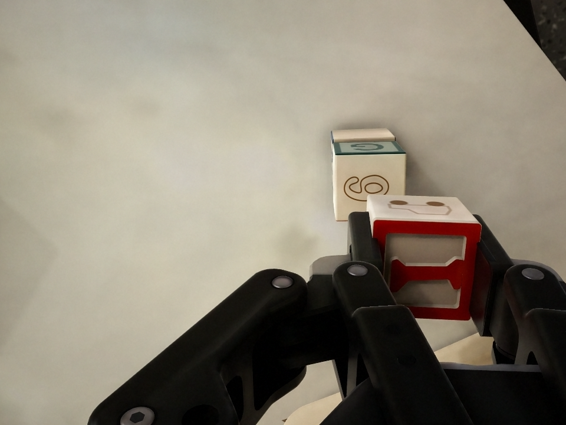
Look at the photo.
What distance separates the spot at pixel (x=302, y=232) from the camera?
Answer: 29.4cm
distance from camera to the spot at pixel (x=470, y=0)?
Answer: 25.4cm
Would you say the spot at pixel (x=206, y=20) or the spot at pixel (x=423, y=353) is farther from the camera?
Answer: the spot at pixel (x=206, y=20)
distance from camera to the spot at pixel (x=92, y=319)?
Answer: 31.9cm
